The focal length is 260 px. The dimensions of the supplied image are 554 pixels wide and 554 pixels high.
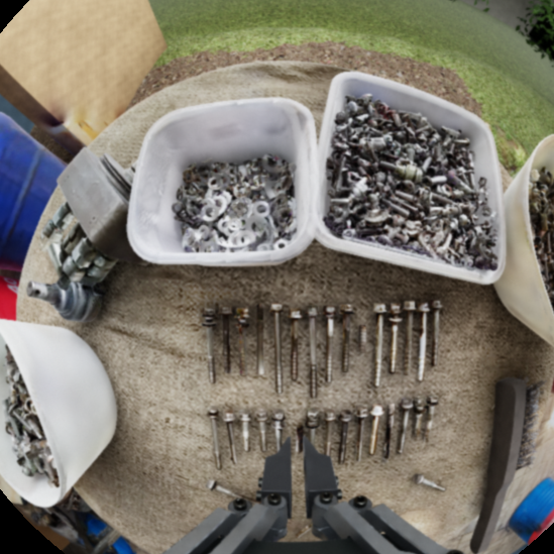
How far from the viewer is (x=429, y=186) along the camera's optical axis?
14.6 centimetres

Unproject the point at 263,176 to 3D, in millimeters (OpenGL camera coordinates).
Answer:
(-10, 71, -170)

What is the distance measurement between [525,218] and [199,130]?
0.721ft

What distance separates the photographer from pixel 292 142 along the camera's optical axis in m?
0.150

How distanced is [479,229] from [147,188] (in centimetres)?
22.1

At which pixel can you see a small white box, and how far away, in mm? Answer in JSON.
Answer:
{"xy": [222, 130], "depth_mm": 145}

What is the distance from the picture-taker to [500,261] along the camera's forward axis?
0.127m

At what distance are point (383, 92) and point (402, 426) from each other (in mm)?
264

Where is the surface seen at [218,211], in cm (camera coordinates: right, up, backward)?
(-4.0, 4.4, -16.7)

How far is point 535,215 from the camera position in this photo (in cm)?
11.8

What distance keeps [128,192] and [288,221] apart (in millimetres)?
100

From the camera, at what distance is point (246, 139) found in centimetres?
15.5

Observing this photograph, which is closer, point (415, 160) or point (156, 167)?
point (156, 167)

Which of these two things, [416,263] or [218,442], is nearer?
[416,263]

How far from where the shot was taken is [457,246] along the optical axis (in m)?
0.145

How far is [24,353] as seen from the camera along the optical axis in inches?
3.64

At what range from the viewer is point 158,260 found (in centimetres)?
11.3

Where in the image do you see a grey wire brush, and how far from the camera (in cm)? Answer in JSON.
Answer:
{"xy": [504, 423], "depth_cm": 13.2}

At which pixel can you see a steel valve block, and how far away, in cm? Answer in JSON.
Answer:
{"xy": [111, 184], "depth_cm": 12.3}

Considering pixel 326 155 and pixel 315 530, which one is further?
pixel 326 155
